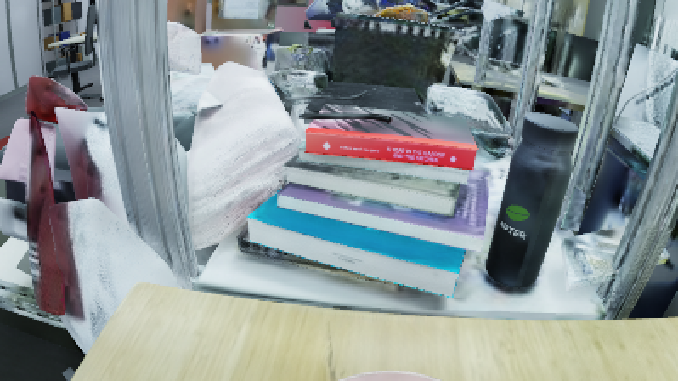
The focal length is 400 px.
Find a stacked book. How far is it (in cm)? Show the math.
Position in the image: (383, 167)
Edge pixels: (299, 149), (466, 180)
Size in pixels = √((466 − 299)² + (180 − 149)²) = 170 px
Physical size ≈ 23.4 cm
Depth = focal length × physical size / size in pixels = 400 × 23.4 / 170 = 55.1 cm
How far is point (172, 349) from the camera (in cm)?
32.1
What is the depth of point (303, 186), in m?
0.545
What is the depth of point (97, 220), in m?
0.402
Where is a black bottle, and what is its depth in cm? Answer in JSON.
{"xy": [519, 262], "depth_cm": 50.1}
